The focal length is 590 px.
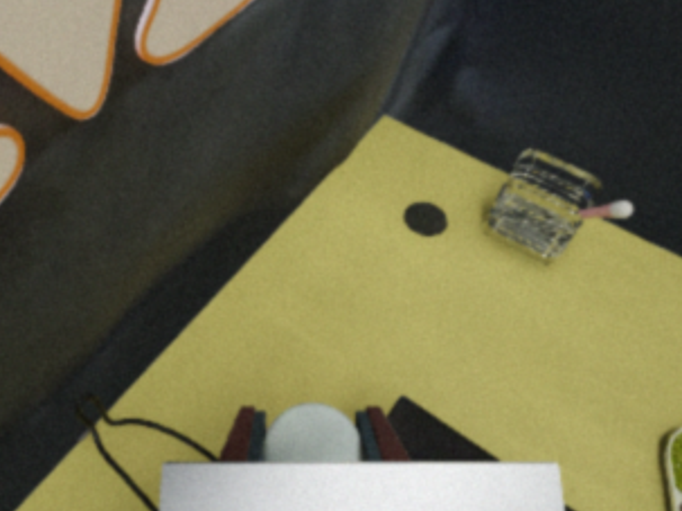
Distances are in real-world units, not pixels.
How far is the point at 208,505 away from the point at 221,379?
621 mm

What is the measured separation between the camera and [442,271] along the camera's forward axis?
29.84 inches

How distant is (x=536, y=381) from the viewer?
0.682 meters

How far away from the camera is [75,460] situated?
1.863ft

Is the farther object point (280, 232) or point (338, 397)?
point (280, 232)

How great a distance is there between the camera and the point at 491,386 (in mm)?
672

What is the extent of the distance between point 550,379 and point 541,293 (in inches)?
4.55

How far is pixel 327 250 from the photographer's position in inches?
29.76

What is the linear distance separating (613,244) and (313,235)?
0.403 m

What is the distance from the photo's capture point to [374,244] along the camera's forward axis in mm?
771

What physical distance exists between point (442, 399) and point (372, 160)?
0.367 meters

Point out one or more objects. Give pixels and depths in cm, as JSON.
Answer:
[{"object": "silver wire basket", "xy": [534, 248], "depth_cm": 78.9}, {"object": "black round disc", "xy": [426, 223], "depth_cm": 79.9}]

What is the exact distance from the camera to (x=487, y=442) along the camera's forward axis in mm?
633

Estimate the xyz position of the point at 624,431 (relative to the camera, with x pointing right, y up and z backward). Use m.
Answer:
(0.301, -0.187, -0.660)

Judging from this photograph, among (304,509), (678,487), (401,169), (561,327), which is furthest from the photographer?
(401,169)

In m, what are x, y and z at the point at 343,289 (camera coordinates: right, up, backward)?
(0.001, -0.041, -0.724)

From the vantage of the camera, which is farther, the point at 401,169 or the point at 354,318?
the point at 401,169

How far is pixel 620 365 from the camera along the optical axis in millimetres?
707
